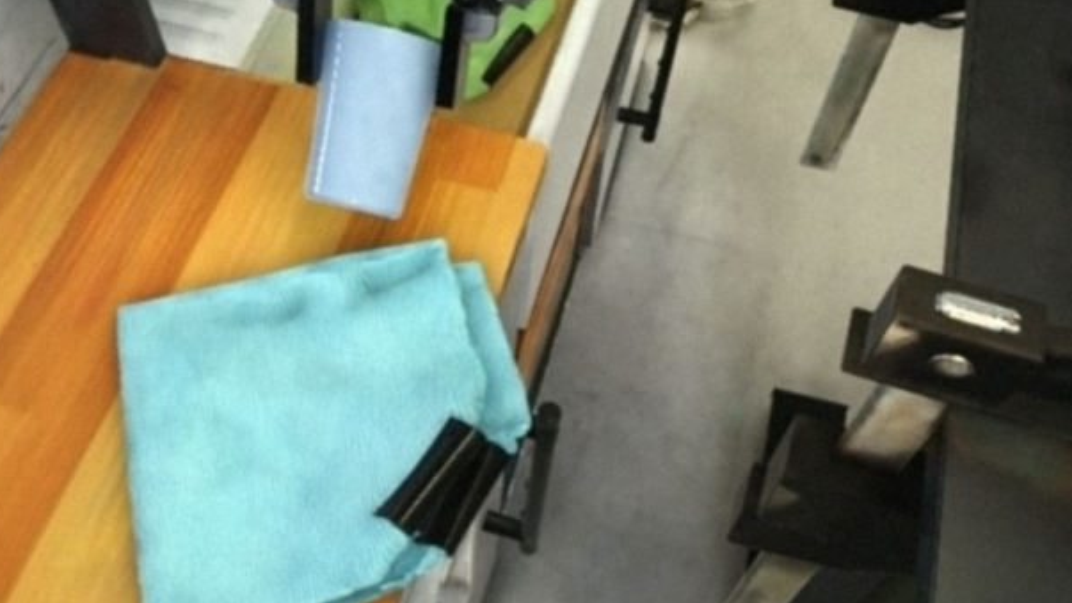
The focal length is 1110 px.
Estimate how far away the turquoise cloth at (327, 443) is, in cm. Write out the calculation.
True span ≈ 15.6 cm
Opposite edges: (130, 490), (525, 398)
Span in pixels = √((525 − 130)² + (490 − 398)²) = 406 px
Depth = focal length × true span / span in pixels = 1110 × 15.6 / 406 = 42.7 cm
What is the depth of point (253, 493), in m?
0.418
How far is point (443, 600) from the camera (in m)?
0.673
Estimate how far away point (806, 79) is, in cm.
134.6
